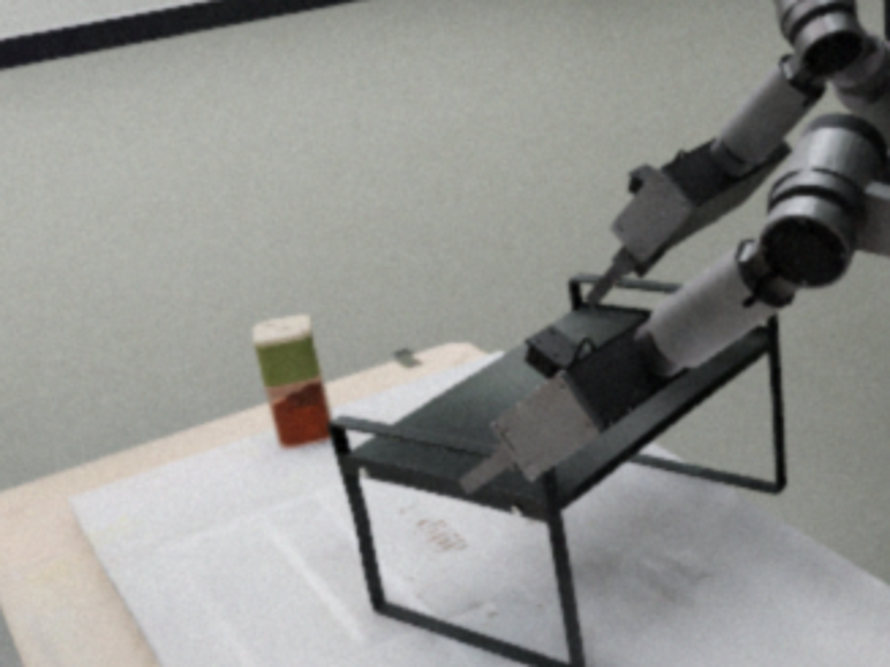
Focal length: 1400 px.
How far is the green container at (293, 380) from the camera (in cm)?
146.5
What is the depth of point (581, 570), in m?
1.176
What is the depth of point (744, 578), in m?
1.130
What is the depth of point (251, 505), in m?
1.368
